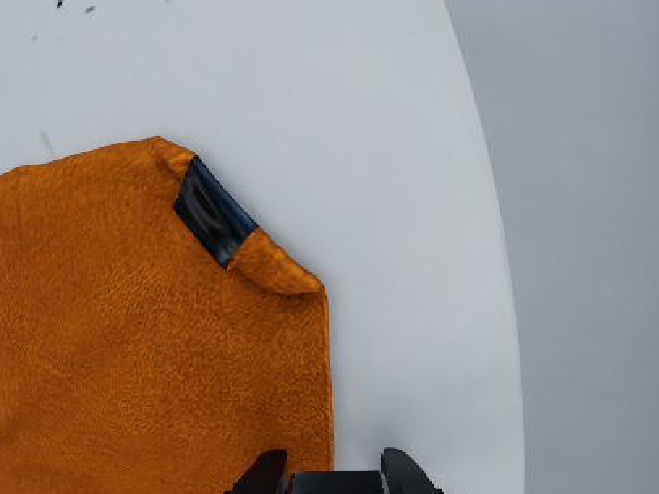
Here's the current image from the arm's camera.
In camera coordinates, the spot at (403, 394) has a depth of 17.7 cm.
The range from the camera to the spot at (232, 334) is 17.3 cm.
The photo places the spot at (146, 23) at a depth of 17.3 cm.
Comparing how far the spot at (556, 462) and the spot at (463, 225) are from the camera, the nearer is the spot at (463, 225).
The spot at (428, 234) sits 17.7 cm from the camera.
